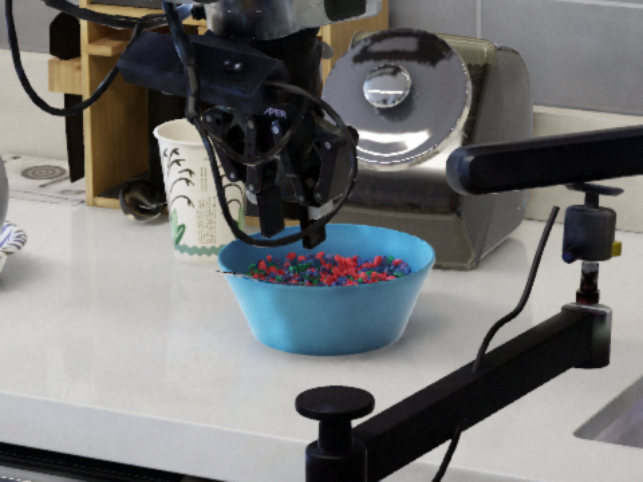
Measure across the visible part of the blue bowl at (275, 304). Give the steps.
Real size: about 14.9 cm
Edge pixels: (232, 289), (421, 289)
Size in the image = 421 - 232 = 189 px
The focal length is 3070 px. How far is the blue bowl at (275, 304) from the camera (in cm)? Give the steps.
Distance = focal length * real size / size in the image = 3070 * 14.9 / 189 = 242.0 cm
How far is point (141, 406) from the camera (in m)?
2.31
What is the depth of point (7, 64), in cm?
298.2
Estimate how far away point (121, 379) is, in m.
2.37
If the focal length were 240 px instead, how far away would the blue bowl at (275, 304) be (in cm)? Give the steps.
Distance = focal length * real size / size in the image = 240 * 14.9 / 189 = 18.9 cm
